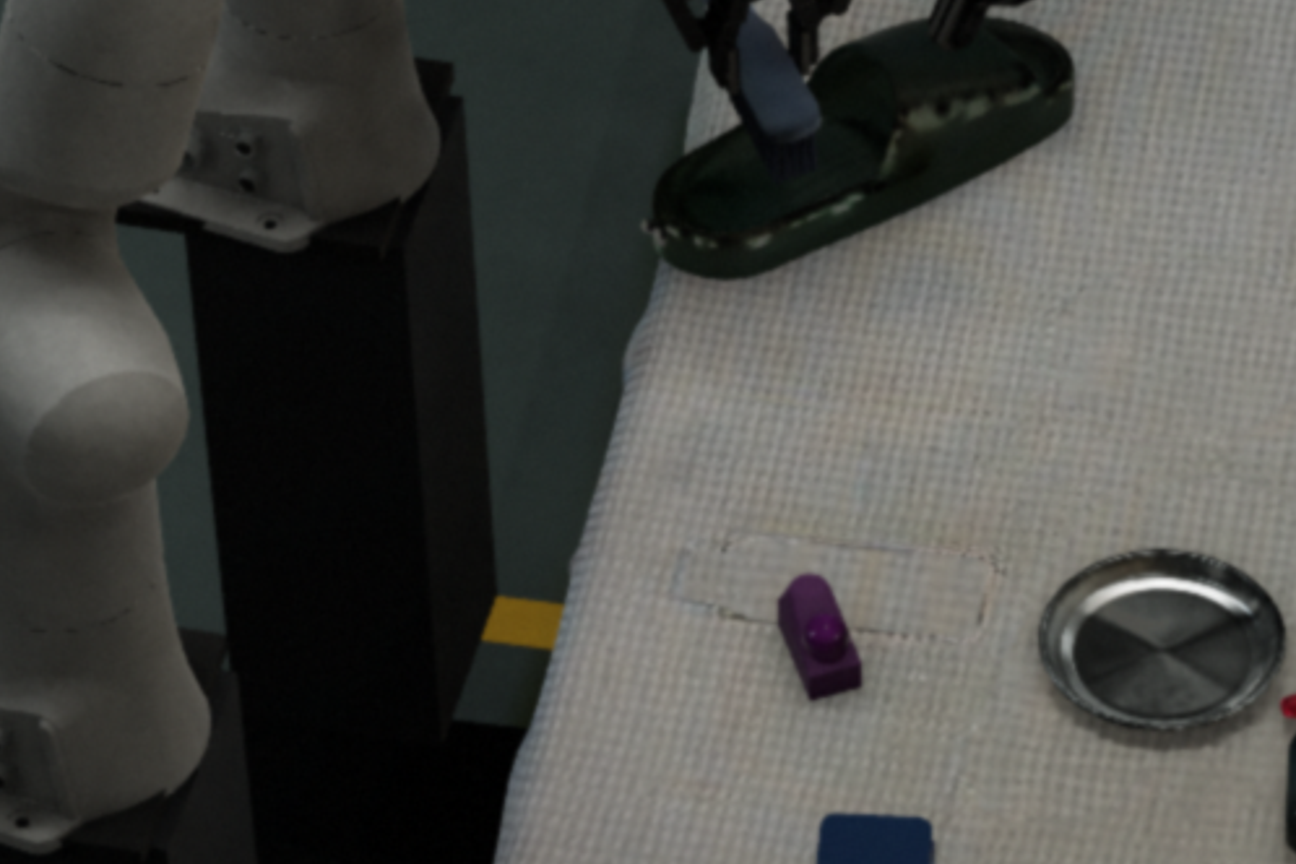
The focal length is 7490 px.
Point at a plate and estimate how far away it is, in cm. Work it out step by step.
Position in the image: (1143, 641)
Edge pixels: (1039, 640), (1284, 640)
Apparent span = 1284 - 1039 = 245 px
Physical span: about 14.1 cm
Distance from the camera = focal length * physical span / apparent span = 7490 * 14.1 / 245 = 431.1 cm
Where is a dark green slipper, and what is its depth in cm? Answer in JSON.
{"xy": [901, 84], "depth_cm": 453.8}
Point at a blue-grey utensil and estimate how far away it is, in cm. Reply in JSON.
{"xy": [774, 115], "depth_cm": 446.4}
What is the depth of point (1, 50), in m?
3.917
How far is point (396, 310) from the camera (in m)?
4.599
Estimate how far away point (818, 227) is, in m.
4.542
